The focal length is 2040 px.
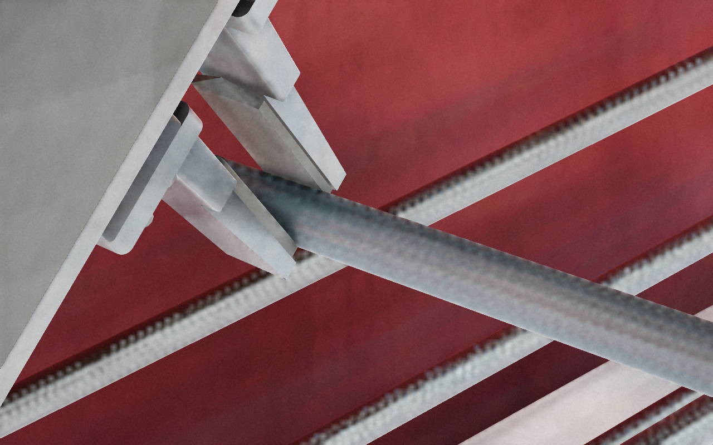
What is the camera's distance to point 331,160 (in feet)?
1.340

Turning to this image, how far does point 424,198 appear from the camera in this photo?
2.135 ft

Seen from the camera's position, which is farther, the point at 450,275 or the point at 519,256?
the point at 519,256

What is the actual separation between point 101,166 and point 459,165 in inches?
23.47

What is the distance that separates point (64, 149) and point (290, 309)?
0.572 m

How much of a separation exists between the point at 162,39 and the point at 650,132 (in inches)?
26.60

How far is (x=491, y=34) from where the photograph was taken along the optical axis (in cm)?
88.7

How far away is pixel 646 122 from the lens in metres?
0.968

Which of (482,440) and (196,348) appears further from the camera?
(482,440)

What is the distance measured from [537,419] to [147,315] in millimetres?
208

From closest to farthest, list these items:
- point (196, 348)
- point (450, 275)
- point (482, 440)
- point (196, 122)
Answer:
point (196, 122)
point (450, 275)
point (196, 348)
point (482, 440)

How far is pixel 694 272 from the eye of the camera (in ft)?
3.382

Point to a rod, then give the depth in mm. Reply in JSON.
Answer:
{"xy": [607, 328], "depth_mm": 361}

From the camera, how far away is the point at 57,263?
31.6 cm

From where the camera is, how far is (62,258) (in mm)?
316

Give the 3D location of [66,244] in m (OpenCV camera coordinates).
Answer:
(-0.045, 0.003, 0.316)

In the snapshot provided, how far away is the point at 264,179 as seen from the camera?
41.5 centimetres

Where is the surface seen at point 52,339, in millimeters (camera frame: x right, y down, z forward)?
(-121, 46, 809)
